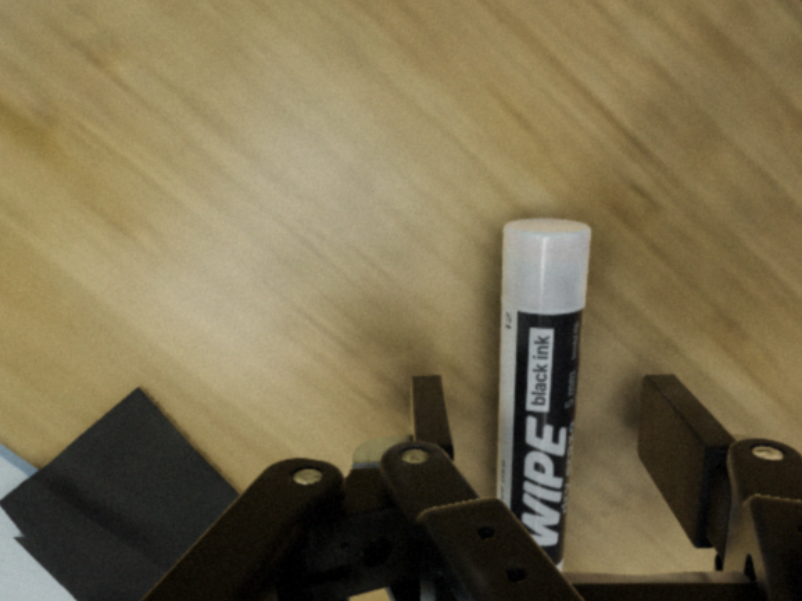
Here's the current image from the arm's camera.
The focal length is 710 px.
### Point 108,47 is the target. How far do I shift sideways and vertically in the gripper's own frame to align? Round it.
left 0.10 m / up 0.08 m

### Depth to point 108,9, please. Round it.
~0.15 m

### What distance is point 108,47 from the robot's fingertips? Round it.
~0.13 m

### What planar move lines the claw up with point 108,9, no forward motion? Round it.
left 0.10 m / up 0.09 m

